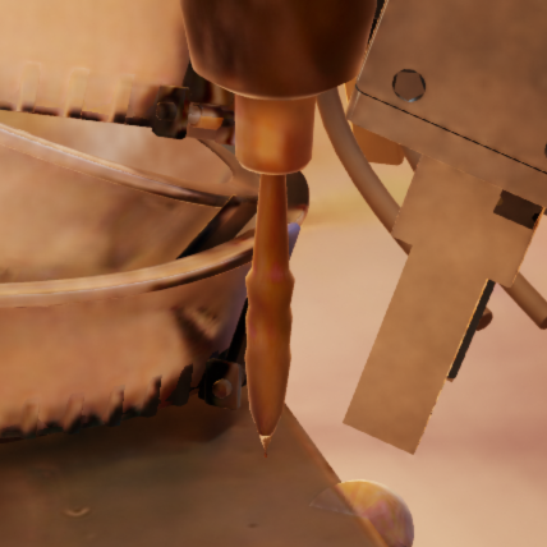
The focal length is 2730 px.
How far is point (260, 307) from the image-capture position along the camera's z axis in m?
0.376

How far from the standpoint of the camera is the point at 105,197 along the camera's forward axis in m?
0.626

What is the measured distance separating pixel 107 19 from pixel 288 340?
24.0 centimetres

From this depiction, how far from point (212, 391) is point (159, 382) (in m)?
0.018

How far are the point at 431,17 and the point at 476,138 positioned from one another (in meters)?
0.021

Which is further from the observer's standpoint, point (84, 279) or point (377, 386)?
point (84, 279)

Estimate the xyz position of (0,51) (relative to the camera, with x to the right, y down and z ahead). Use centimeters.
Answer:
(-6.0, -4.9, 60.4)

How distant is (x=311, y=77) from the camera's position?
1.163ft

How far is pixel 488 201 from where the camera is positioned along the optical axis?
502mm

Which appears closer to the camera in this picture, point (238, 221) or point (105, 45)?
point (105, 45)

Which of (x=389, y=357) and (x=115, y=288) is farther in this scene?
(x=115, y=288)

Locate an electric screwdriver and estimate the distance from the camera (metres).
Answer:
(283, 18), 0.349 metres

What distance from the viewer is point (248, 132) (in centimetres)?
36.5

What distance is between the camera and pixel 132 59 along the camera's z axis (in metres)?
0.612

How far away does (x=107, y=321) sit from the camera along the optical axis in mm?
634

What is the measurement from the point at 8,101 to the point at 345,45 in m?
0.262

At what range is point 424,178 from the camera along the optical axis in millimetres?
504

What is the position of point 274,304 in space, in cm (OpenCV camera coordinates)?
(0.0, 0.4, 37.5)
